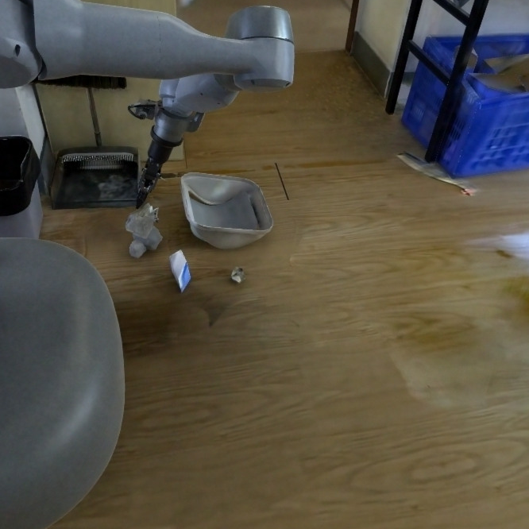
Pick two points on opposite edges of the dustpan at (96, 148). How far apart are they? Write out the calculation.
Real span ≈ 21.9 cm
Opposite edges: (65, 148), (138, 148)
Span in pixels = 138 - 65 = 73 px
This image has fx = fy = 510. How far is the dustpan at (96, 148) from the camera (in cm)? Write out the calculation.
Distance = focal length * real span / span in pixels = 510 * 21.9 / 73 = 153.0 cm
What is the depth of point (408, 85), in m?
2.136
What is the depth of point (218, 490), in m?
0.944
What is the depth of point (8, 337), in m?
0.836
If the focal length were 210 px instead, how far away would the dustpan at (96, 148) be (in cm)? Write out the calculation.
Distance = focal length * real span / span in pixels = 210 * 21.9 / 73 = 63.0 cm
